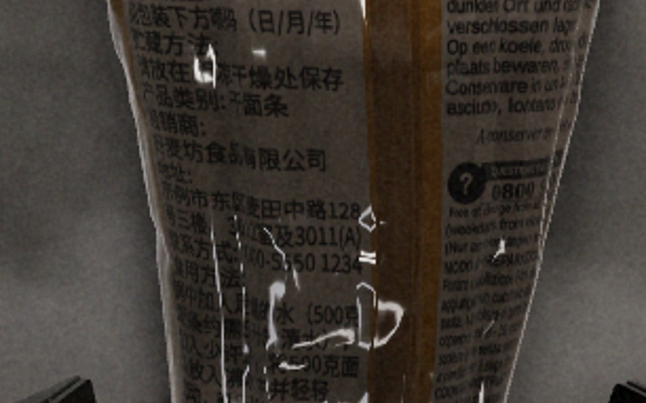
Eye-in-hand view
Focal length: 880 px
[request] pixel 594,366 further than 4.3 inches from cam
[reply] yes
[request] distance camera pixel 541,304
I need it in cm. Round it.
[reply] about 17 centimetres
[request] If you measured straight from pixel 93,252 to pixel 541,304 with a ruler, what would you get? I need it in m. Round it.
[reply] about 0.08 metres
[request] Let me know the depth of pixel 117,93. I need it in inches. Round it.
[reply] about 6 inches
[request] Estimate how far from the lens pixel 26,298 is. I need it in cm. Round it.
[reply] about 16 centimetres
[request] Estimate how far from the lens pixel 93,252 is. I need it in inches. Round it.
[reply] about 6 inches
